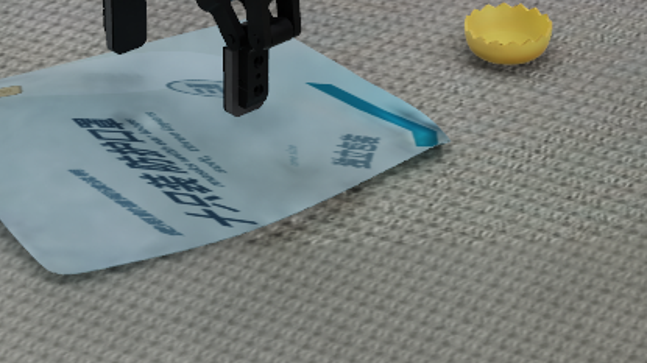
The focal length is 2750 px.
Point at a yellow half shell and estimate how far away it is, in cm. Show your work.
Location: (518, 33)
Edges: (464, 34), (551, 34)
Apparent span = 551 − 464 = 87 px
Physical span ≈ 4.6 cm
Distance from the camera = focal length × physical span ÷ apparent span = 2750 × 4.6 ÷ 87 = 145.4 cm
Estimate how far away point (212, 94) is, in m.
1.420
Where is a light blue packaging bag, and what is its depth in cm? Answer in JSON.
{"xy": [161, 148], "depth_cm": 137.9}
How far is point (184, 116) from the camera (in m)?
1.401
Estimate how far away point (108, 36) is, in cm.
141.8
